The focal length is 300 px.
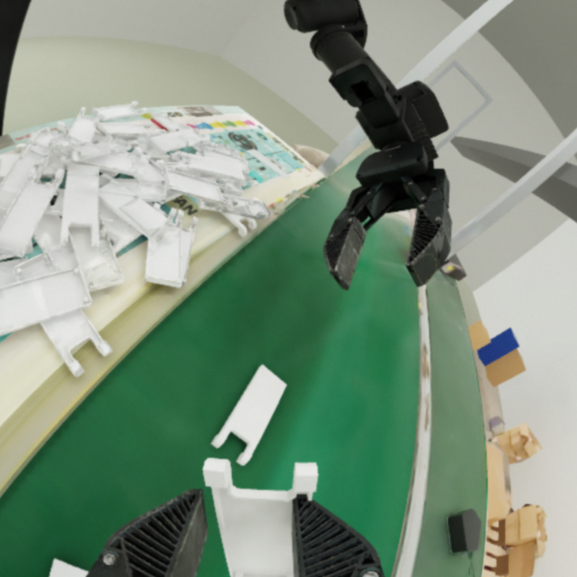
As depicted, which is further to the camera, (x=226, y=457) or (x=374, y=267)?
(x=374, y=267)

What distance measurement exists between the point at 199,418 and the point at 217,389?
38 millimetres

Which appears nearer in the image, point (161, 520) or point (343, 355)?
point (161, 520)

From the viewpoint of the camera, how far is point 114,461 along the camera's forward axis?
0.178m

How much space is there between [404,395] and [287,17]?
2.355 ft

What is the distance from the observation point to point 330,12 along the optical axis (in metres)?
0.354

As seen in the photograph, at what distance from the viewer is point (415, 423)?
0.453m

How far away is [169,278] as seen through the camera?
27.9 cm

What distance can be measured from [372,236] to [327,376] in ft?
1.804

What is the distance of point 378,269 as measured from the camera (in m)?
0.713

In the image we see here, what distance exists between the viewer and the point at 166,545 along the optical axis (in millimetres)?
64

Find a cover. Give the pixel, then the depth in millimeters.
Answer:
(259, 529), 101 millimeters

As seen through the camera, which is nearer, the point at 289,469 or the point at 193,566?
the point at 193,566

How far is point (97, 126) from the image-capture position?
0.303 m

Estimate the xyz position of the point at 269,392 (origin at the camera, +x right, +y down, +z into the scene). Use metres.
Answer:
(-0.019, 0.110, 0.301)

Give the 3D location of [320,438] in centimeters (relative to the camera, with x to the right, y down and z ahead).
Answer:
(3.9, 17.6, 31.8)

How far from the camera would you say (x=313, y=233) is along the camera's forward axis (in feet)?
1.971

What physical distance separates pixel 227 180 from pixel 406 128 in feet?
0.915
